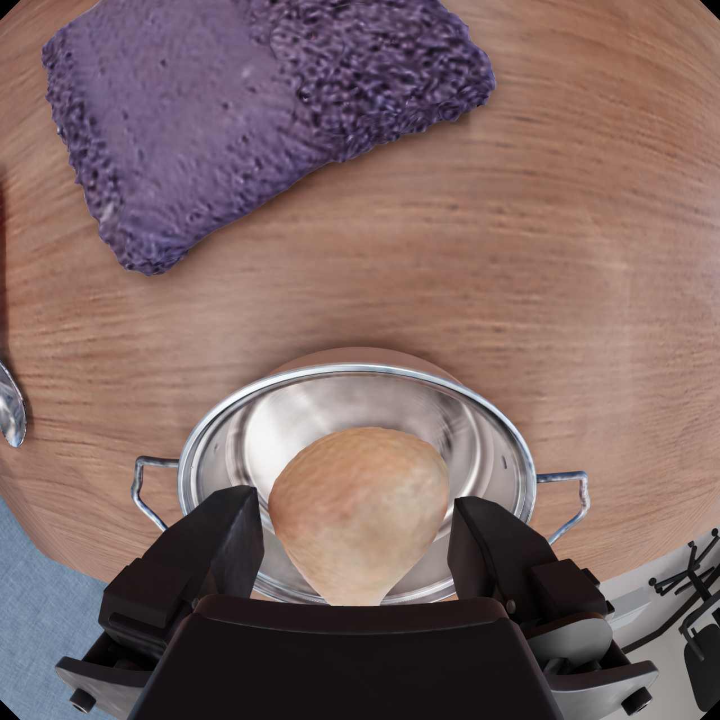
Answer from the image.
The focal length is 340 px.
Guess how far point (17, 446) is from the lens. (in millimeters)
104
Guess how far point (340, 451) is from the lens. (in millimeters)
80
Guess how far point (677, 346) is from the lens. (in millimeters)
95
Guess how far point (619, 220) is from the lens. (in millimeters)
80
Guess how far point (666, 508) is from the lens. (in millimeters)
131
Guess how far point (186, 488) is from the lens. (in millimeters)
80
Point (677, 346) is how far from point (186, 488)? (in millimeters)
180
